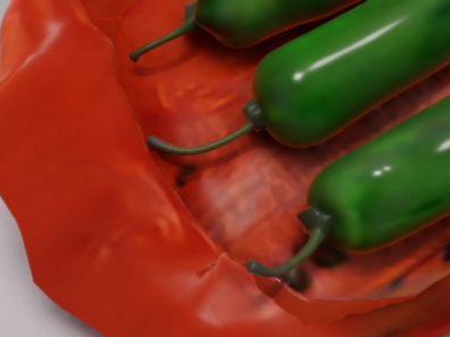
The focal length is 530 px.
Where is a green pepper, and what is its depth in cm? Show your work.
Location: (407, 194)
Edge pixels: (381, 134), (427, 226)
Size in the image = sqrt((427 - 381)^2 + (226 - 134)^2) = 103 px
Actual size: about 3.4 cm
Distance from the camera = focal length * actual size / size in the image = 530 * 3.4 / 103 = 17.5 cm
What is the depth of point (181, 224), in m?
0.18
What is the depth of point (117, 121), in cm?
17.8
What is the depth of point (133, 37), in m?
0.23
